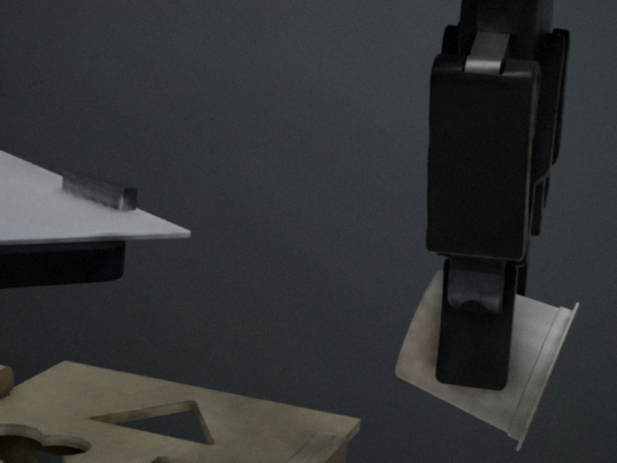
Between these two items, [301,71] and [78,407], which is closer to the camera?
[78,407]

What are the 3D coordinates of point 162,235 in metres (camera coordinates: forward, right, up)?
(0.756, -0.075, -0.002)

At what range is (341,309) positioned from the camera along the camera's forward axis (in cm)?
159.8

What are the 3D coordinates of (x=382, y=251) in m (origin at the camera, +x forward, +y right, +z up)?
(1.584, 0.080, -0.022)

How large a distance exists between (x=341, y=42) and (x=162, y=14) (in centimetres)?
19.0

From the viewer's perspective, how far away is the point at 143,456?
497mm

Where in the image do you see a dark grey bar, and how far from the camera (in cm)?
(75, 182), 83.2 cm

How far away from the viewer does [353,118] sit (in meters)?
1.56

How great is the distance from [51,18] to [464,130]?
122.0 cm

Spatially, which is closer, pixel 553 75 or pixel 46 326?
pixel 553 75

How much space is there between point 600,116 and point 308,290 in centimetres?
36.1

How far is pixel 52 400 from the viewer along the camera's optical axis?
543 mm

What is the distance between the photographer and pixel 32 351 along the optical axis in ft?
5.33

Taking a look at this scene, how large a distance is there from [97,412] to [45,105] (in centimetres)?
107.2

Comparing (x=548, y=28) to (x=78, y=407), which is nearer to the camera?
(x=548, y=28)

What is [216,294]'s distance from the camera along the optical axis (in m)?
1.60

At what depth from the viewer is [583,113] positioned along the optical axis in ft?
5.07

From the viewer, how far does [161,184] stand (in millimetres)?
1580

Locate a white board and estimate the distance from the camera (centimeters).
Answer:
[24,219], 75.5 centimeters
